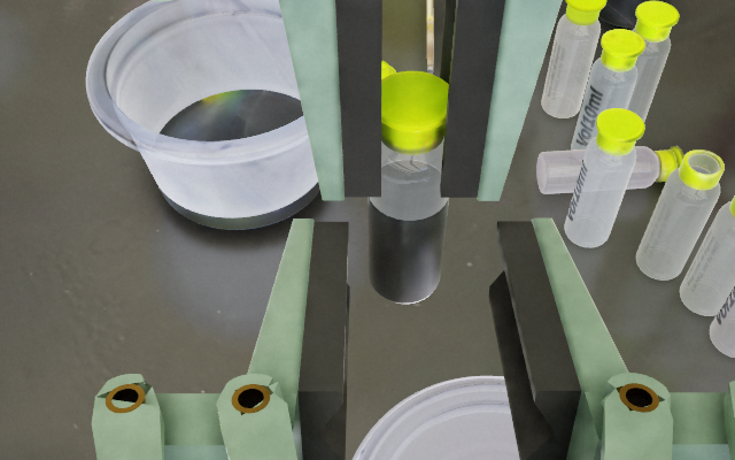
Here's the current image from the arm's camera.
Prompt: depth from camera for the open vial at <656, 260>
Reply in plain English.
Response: About 297 millimeters.

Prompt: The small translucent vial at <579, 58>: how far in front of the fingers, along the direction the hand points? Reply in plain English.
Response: 174 millimeters or so.

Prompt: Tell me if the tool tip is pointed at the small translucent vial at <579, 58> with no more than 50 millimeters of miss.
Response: No

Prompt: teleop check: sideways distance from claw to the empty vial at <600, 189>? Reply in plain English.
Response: Maybe 73 millimeters to the right.

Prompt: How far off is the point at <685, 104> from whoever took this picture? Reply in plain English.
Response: 369 millimeters, roughly.

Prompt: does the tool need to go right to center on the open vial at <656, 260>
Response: Yes

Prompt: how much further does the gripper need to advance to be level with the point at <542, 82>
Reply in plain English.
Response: Approx. 209 millimeters.

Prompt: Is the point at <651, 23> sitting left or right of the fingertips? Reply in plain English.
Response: Right!

